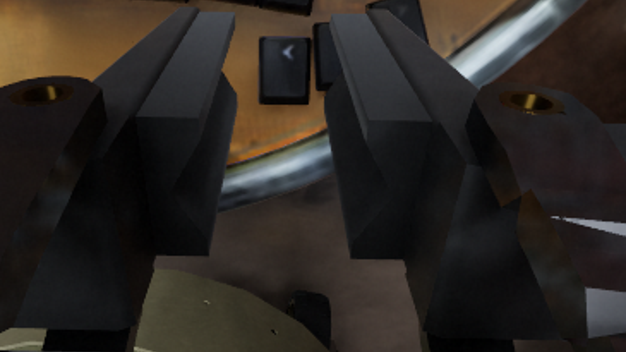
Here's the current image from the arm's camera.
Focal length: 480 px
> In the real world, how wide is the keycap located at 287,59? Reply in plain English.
roughly 0.013m
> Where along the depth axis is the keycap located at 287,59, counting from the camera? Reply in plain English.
It's roughly 0.127m from the lens.
